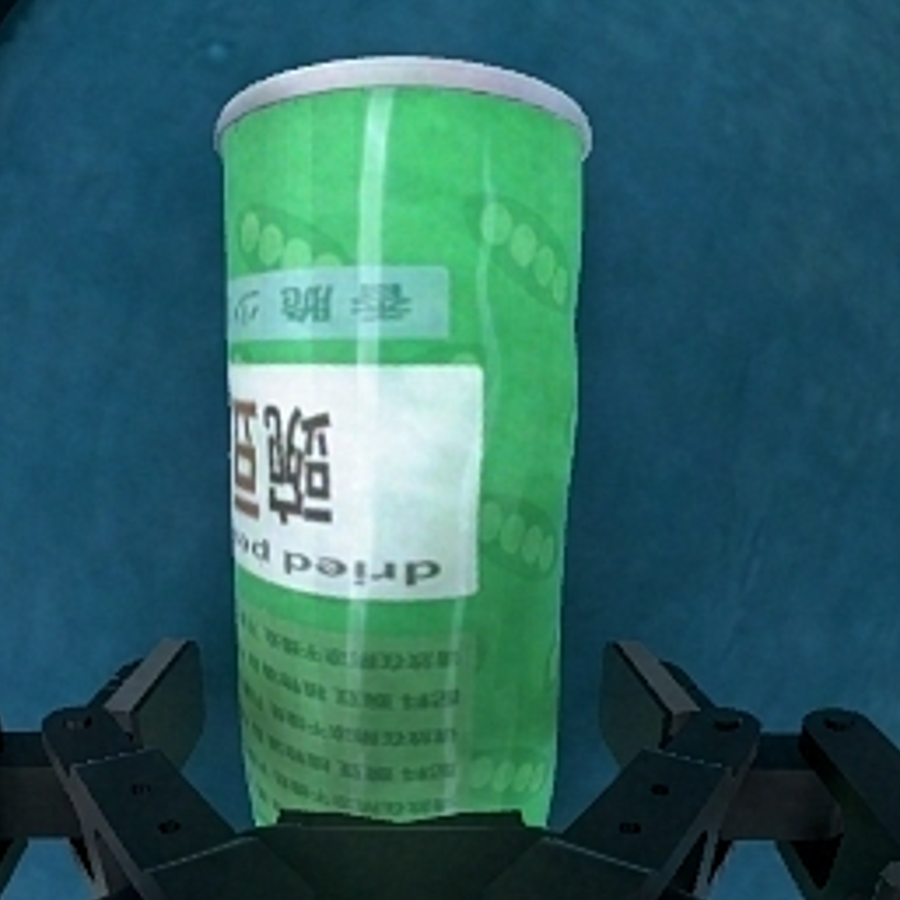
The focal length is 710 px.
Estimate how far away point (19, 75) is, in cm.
16.0
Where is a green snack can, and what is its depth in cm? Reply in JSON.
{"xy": [411, 295], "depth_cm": 9.8}
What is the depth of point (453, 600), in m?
0.102
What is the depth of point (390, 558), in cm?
10.0
